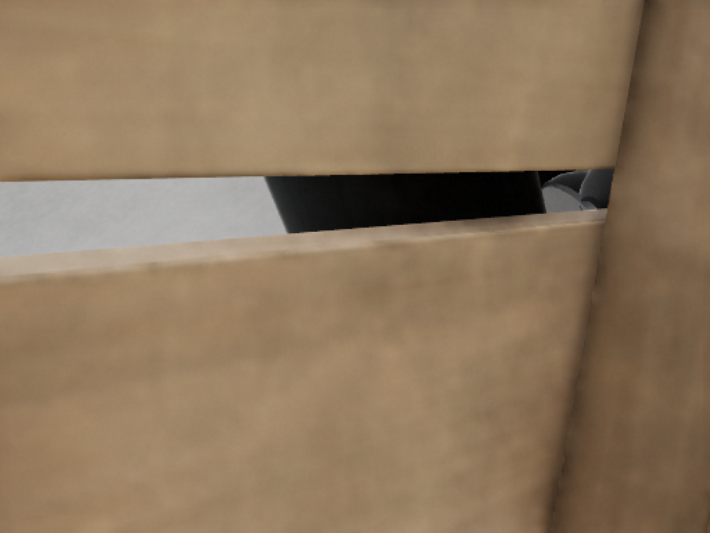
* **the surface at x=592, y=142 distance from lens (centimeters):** 17.3
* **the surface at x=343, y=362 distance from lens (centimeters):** 13.7
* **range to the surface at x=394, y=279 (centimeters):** 14.2
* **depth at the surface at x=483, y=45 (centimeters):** 14.4
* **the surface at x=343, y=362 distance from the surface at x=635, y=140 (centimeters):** 7.0
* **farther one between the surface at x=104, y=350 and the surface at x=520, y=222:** surface at x=520, y=222
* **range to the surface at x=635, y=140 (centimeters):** 17.8
